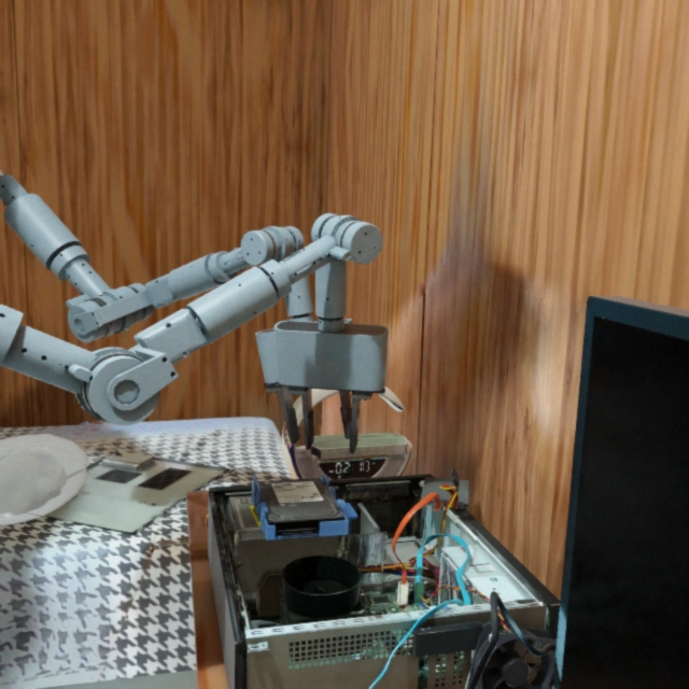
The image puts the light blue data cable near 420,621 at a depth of 76.9 cm.
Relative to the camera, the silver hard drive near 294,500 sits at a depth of 102.2 cm.
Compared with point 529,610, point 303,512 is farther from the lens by 17.4 cm.
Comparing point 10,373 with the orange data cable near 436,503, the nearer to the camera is the orange data cable near 436,503.
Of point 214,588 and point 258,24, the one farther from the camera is point 258,24.
